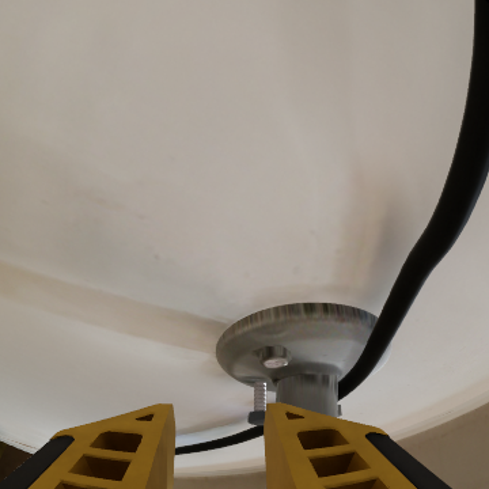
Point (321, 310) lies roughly 4.6 centimeters from the fingertips.
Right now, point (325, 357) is 4.5 centimeters from the gripper tips.
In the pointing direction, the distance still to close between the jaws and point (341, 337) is 1.4 centimeters.
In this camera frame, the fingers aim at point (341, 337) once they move up.
